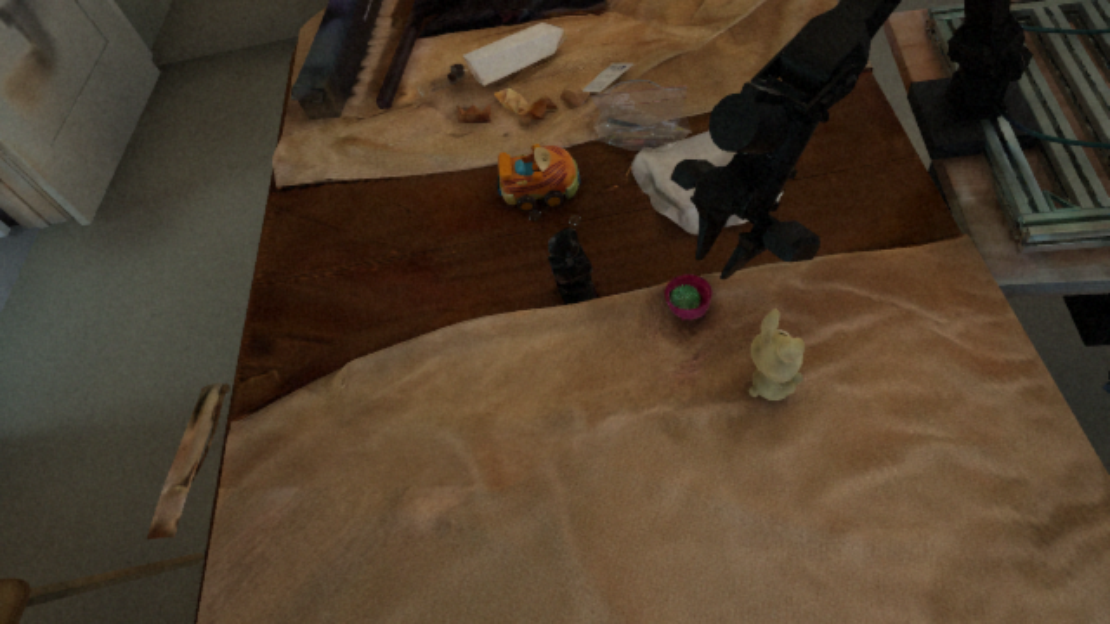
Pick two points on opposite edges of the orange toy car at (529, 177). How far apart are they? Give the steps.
Real span ≈ 12.1 cm
Edge pixels: (498, 184), (577, 168)
Span in the image = sqrt((577 - 498)^2 + (184 - 168)^2) = 81 px
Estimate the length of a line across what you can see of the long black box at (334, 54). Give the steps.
Real span ≈ 9.5 cm
Edge pixels: (310, 45), (360, 65)
Span in the image = sqrt((360 - 310)^2 + (65 - 45)^2) = 54 px
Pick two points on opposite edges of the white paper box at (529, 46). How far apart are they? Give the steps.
Real span ≈ 17.2 cm
Edge pixels: (471, 71), (563, 32)
Span in the image = sqrt((563 - 471)^2 + (71 - 32)^2) = 100 px
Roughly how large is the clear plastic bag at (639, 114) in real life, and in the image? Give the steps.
Real span ≈ 13.3 cm
Edge pixels: (598, 117), (684, 112)
Span in the image = sqrt((684 - 598)^2 + (117 - 112)^2) = 86 px
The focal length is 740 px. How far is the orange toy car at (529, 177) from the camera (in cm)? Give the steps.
Distance = focal length * real span / span in the image = 740 * 12.1 / 81 = 110.5 cm
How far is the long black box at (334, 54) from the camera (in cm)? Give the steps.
Distance = focal length * real span / span in the image = 740 * 9.5 / 54 = 130.2 cm
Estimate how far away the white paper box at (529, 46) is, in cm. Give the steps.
Distance = focal length * real span / span in the image = 740 * 17.2 / 100 = 127.3 cm
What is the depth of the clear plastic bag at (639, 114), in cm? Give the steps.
Distance = focal length * real span / span in the image = 740 * 13.3 / 86 = 114.4 cm
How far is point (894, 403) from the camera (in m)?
0.844
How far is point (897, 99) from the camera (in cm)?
213.5
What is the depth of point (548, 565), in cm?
81.1
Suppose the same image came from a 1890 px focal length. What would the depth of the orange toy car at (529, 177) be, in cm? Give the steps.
Distance = focal length * real span / span in the image = 1890 * 12.1 / 81 = 282.3 cm
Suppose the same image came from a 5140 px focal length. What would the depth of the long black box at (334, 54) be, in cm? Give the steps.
Distance = focal length * real span / span in the image = 5140 * 9.5 / 54 = 904.3 cm
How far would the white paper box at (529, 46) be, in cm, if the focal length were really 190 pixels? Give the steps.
Distance = focal length * real span / span in the image = 190 * 17.2 / 100 = 32.7 cm
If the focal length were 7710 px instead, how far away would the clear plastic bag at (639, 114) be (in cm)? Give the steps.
Distance = focal length * real span / span in the image = 7710 * 13.3 / 86 = 1192.4 cm
